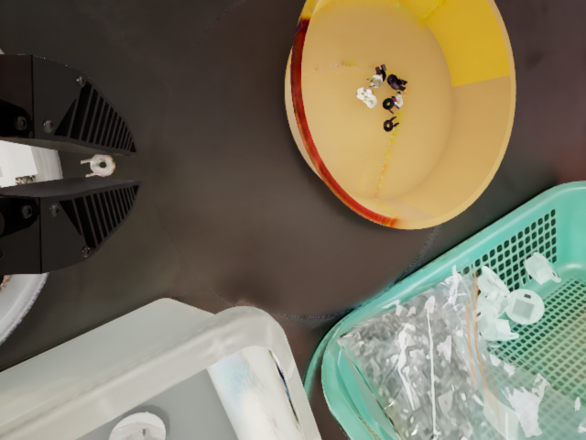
The round yellow tub at (x=449, y=82): how far in front of the fingers, along the direction the hand points?
Answer: 23cm
What's the horizontal offset of the white housing at (x=493, y=291) from the tool tip in this view?
Answer: right 25cm
The round yellow tub at (x=449, y=82) is the target. How far do I shift sideways and vertically to align?
Answer: right 20cm; up 8cm
Can you tell how far the white housing at (x=493, y=291) is from the camera?
Answer: 38cm
In the camera on the hand, the white housing at (x=493, y=291) is how much up or down from the gripper center line?
Answer: down 11cm
